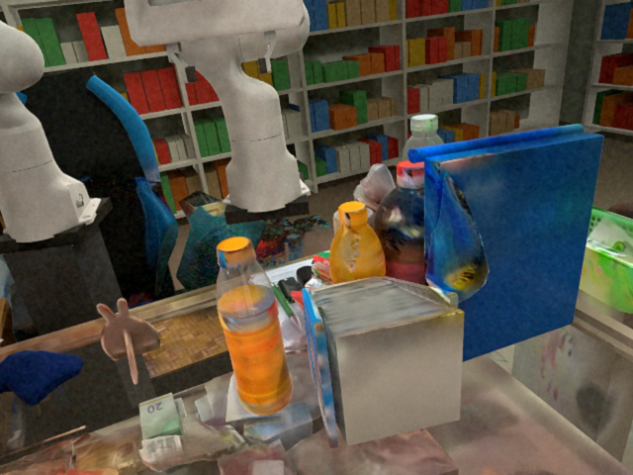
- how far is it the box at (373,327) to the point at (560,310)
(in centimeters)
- approximately 31.3 cm
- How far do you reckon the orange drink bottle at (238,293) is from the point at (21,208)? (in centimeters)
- approximately 66.7 cm
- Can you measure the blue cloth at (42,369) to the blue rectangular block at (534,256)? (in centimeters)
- approximately 64.0 cm
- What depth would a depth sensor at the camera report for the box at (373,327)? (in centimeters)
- approximately 42.1 cm
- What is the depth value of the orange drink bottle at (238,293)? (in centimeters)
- approximately 44.8 cm
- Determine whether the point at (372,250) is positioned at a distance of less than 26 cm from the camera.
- no
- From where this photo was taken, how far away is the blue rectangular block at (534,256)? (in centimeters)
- approximately 53.9 cm
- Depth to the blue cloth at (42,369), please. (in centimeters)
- approximately 59.2 cm
